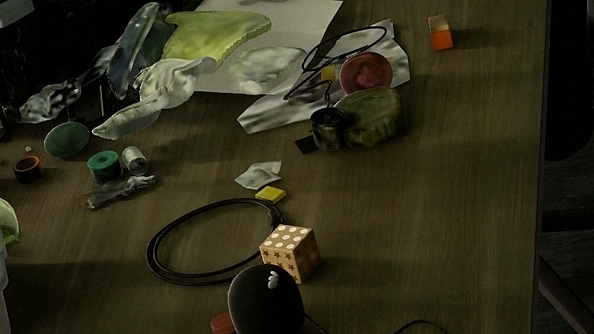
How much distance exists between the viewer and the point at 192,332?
10.178ft

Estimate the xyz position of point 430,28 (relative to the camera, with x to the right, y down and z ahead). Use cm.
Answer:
(21.1, -21.8, 359.5)

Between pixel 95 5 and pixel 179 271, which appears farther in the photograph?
pixel 95 5

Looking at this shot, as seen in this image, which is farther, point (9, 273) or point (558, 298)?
point (558, 298)

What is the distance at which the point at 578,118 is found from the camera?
379.6 cm

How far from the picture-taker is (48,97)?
3652 millimetres

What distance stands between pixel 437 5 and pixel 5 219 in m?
0.87

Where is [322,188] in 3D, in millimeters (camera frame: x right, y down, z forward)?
(37, 31, 3342)

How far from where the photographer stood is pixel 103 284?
325.9 centimetres

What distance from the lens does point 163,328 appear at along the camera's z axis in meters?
3.12

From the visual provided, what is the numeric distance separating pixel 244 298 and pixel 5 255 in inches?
16.44

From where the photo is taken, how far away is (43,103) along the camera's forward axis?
144.10 inches

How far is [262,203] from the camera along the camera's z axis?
10.901 ft

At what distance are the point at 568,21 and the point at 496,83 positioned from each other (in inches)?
24.83

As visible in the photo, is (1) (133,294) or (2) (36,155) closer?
(1) (133,294)

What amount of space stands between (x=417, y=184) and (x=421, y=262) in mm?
203

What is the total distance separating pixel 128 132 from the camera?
3.56 meters
